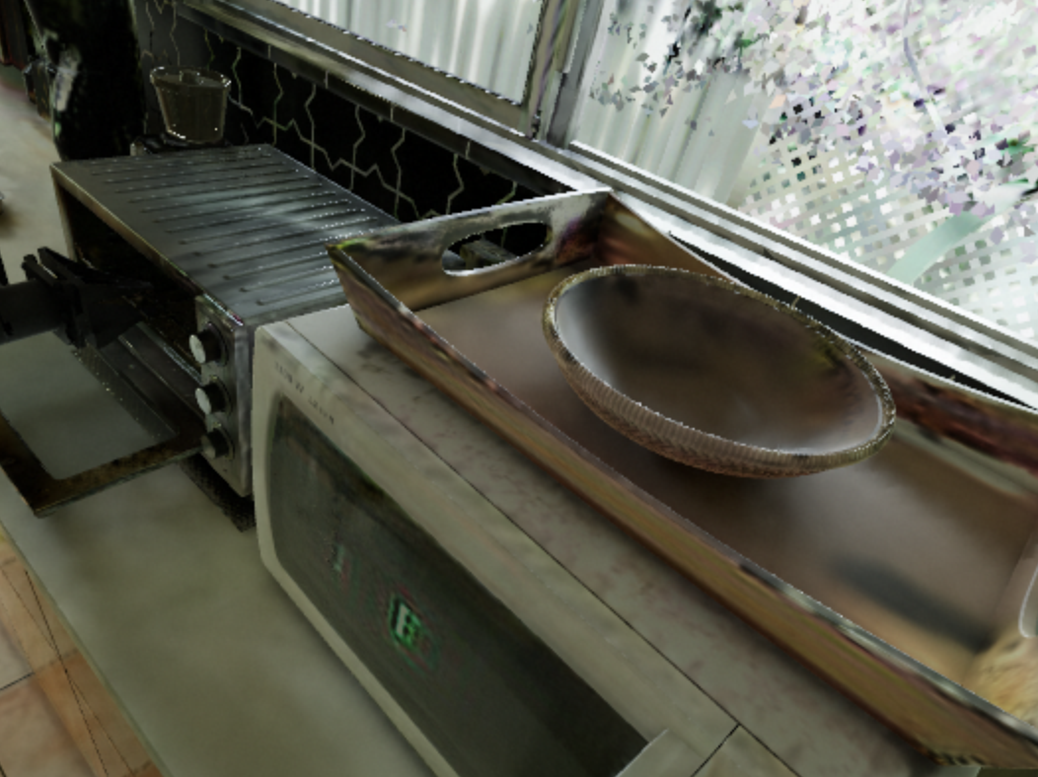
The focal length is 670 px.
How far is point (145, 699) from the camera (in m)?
0.596
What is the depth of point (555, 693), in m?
0.392
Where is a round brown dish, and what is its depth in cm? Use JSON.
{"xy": [634, 338], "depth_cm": 54.8}
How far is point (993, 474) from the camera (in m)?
0.526
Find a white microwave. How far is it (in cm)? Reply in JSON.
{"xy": [583, 734], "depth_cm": 38.6}
